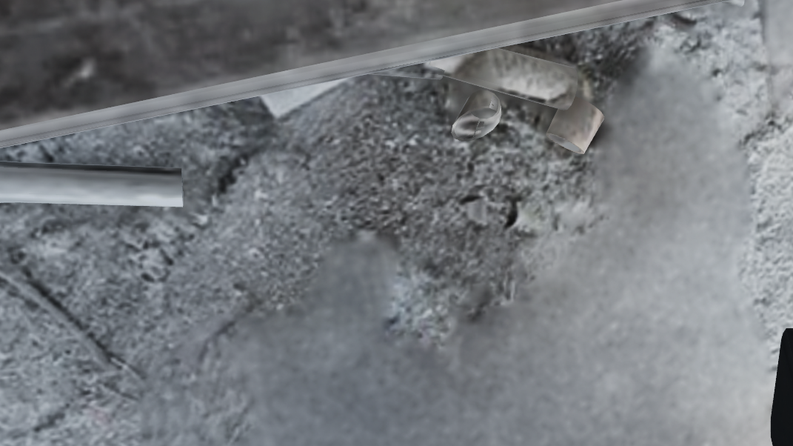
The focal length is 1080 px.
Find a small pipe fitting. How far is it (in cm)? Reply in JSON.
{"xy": [574, 131], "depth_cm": 96.1}
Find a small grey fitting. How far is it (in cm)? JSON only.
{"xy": [464, 124], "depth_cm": 91.9}
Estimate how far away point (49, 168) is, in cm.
89.1
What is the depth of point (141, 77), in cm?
23.5
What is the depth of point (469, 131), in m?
0.926
